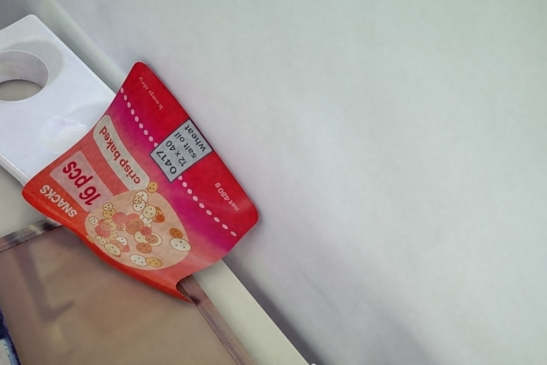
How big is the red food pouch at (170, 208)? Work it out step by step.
Physical size: about 23.3 cm
Opposite edges: (86, 133), (223, 256)
Size in the image = sqrt((223 - 86)^2 + (256 - 133)^2) = 184 px
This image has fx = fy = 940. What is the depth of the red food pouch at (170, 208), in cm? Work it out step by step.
Depth = focal length * physical size / size in the image = 940 * 23.3 / 184 = 119.0 cm
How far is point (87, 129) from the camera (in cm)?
121.4
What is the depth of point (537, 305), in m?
0.737
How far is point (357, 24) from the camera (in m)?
0.771
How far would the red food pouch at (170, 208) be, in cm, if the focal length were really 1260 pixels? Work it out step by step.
Depth = focal length * physical size / size in the image = 1260 * 23.3 / 184 = 159.6 cm
